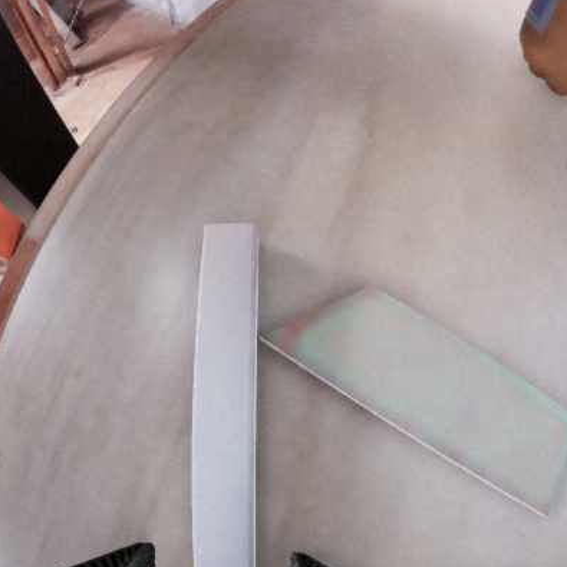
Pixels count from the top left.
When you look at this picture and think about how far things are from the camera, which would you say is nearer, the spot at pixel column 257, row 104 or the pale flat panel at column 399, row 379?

pale flat panel at column 399, row 379

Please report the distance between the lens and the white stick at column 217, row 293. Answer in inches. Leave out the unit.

5

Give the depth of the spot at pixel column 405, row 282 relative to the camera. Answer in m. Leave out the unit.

0.15

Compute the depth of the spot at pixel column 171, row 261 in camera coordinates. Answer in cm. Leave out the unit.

15

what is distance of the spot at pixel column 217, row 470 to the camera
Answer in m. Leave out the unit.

0.10

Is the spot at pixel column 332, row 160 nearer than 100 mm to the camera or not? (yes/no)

no

